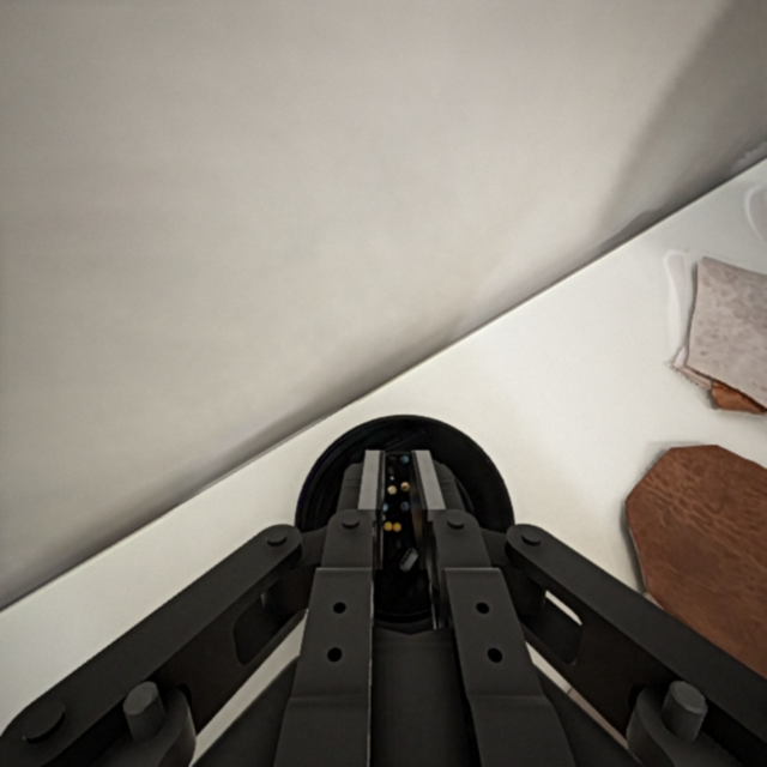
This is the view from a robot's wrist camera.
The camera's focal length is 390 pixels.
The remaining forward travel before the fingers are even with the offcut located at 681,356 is 12.6 centimeters.
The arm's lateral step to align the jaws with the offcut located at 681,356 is 19.2 centimeters right.
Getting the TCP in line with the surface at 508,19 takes 3.0 centimeters right and 14.2 centimeters up.
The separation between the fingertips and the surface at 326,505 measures 5.9 centimeters.
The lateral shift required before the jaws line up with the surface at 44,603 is 17.2 centimeters left.
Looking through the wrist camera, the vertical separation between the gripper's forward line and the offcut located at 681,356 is 1.3 centimeters up.
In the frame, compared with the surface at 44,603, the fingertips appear higher.
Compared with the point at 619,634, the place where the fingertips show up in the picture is higher.
